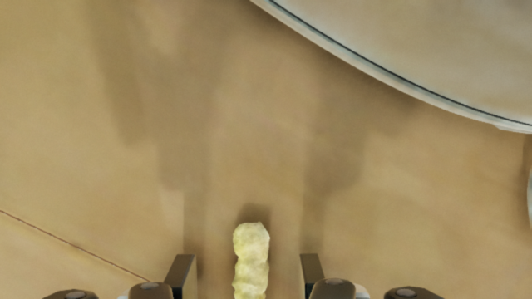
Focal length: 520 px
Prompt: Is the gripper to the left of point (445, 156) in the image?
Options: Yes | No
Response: Yes

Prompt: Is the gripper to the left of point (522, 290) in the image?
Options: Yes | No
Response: Yes

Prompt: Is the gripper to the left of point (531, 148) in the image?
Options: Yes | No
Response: Yes

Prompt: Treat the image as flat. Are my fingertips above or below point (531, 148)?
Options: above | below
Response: below

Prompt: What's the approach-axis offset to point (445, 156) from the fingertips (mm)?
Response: 5 mm

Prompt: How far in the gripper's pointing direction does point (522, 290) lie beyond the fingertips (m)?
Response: 0.006 m

